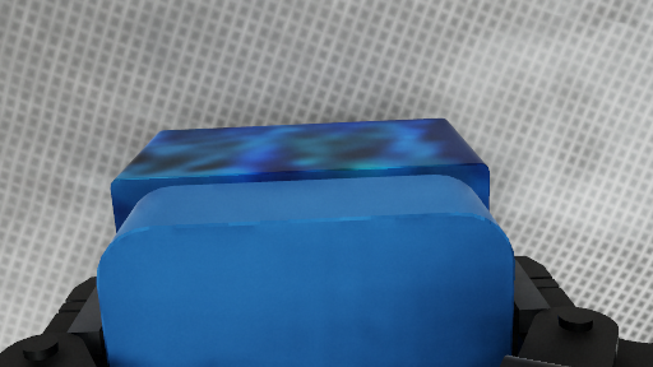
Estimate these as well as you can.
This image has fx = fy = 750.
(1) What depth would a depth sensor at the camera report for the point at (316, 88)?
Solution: 16.4 cm
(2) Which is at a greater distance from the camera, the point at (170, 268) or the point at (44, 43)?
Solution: The point at (44, 43)
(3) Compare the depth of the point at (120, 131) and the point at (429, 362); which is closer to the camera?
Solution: The point at (429, 362)
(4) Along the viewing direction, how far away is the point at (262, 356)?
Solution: 11.2 cm
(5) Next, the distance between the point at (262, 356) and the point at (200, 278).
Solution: 1.5 cm
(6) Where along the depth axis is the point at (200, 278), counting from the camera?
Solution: 10.8 cm
